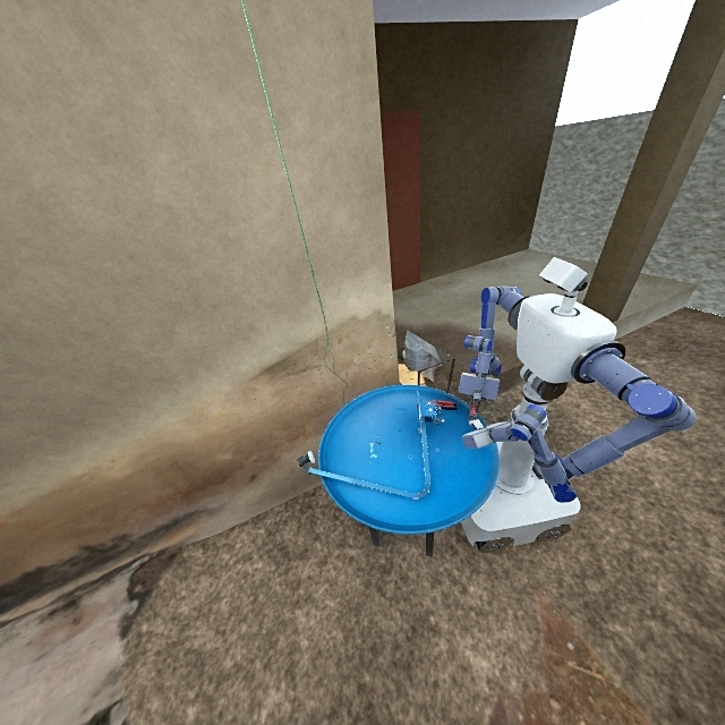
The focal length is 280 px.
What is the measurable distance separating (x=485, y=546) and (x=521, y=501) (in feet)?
1.064

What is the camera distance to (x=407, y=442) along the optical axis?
3.985 feet

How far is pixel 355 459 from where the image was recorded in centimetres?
117.8

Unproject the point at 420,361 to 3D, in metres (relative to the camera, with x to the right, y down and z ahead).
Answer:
(0.416, -0.004, 1.964)

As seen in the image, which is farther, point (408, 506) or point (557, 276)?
point (408, 506)

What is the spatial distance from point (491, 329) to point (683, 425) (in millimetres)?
762

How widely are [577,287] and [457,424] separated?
70.4cm

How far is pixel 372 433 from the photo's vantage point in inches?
49.84

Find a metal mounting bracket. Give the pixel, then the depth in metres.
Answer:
(427, 406), 1.186 metres

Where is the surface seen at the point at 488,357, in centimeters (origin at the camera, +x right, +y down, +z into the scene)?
(51.8, -2.1, 113.0)

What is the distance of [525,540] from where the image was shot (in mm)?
1552

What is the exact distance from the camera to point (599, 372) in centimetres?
86.4

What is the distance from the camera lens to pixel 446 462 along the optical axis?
44.69 inches

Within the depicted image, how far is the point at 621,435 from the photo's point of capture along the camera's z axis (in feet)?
2.743

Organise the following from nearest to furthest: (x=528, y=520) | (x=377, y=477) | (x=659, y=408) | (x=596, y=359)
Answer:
(x=659, y=408) → (x=596, y=359) → (x=377, y=477) → (x=528, y=520)

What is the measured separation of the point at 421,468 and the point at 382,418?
0.299m

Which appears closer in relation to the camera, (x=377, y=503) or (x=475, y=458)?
(x=377, y=503)

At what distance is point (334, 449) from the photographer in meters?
1.237
